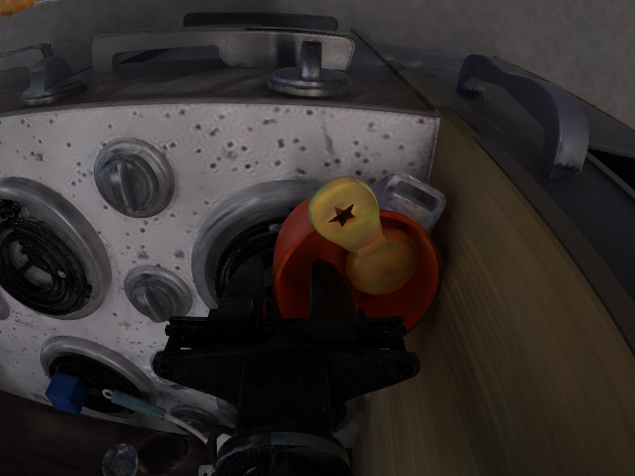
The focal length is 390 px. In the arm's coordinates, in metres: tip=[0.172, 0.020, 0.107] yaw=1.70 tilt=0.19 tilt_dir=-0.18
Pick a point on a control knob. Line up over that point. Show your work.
Control knob: at (311, 61)
Spot straight below the gripper: (290, 248)
Gap right in the image ≈ 0.009 m
Gap up in the image ≈ 0.091 m
Image right, in the arm's axes = (cos(yaw), sin(yaw)) = (cos(1.70), sin(1.70)) = (-0.129, 0.992)
Image up, in the arm's axes = (-sin(yaw), cos(yaw)) = (-0.992, -0.129)
Move = gap right · image right + gap up · image up = 0.009 · (-0.129, 0.992) + 0.091 · (-0.992, -0.129) = (-0.091, -0.003) m
Goal = tip + move = (0.172, 0.020) + (-0.091, -0.003) = (0.081, 0.017) m
Distance to move = √((-0.091)² + (-0.003)²) = 0.091 m
Lined up to begin with (within 0.02 m)? 0.091 ≥ 0.02, so no
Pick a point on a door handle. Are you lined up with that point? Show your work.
Door handle: at (252, 45)
Spot straight below the gripper: (290, 248)
Gap right in the image ≈ -0.041 m
Gap up in the image ≈ 0.089 m
Image right, in the arm's axes = (cos(yaw), sin(yaw)) = (cos(1.70), sin(1.70)) = (-0.129, 0.992)
Image up, in the arm's axes = (-sin(yaw), cos(yaw)) = (-0.992, -0.129)
Move = gap right · image right + gap up · image up = -0.041 · (-0.129, 0.992) + 0.089 · (-0.992, -0.129) = (-0.083, -0.052) m
Goal = tip + move = (0.172, 0.020) + (-0.083, -0.052) = (0.089, -0.032) m
Distance to move = √((-0.083)² + (-0.052)²) = 0.098 m
Lined up (within 0.02 m)? 0.098 ≥ 0.02, so no
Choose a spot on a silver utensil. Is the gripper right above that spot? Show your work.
Silver utensil: at (105, 462)
Spot straight below the gripper: (290, 248)
Gap right in the image ≈ -0.189 m
Gap up in the image ≈ -0.251 m
Image right, in the arm's axes = (cos(yaw), sin(yaw)) = (cos(1.70), sin(1.70)) = (-0.129, 0.992)
Image up, in the arm's axes = (-sin(yaw), cos(yaw)) = (-0.992, -0.129)
Move = gap right · image right + gap up · image up = -0.189 · (-0.129, 0.992) + (-0.251) · (-0.992, -0.129) = (0.273, -0.155) m
Goal = tip + move = (0.172, 0.020) + (0.273, -0.155) = (0.445, -0.135) m
Distance to move = √(0.273² + (-0.155)²) = 0.314 m
Lined up (within 0.02 m)? 0.314 ≥ 0.02, so no
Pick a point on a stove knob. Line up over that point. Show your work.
Stove knob: at (132, 192)
Spot straight below the gripper: (290, 248)
Gap right in the image ≈ -0.093 m
Gap up in the image ≈ 0.027 m
Image right, in the arm's axes = (cos(yaw), sin(yaw)) = (cos(1.70), sin(1.70)) = (-0.129, 0.992)
Image up, in the arm's axes = (-sin(yaw), cos(yaw)) = (-0.992, -0.129)
Move = gap right · image right + gap up · image up = -0.093 · (-0.129, 0.992) + 0.027 · (-0.992, -0.129) = (-0.015, -0.096) m
Goal = tip + move = (0.172, 0.020) + (-0.015, -0.096) = (0.157, -0.076) m
Distance to move = √((-0.015)² + (-0.096)²) = 0.097 m
Lined up to begin with (within 0.02 m)? 0.097 ≥ 0.02, so no
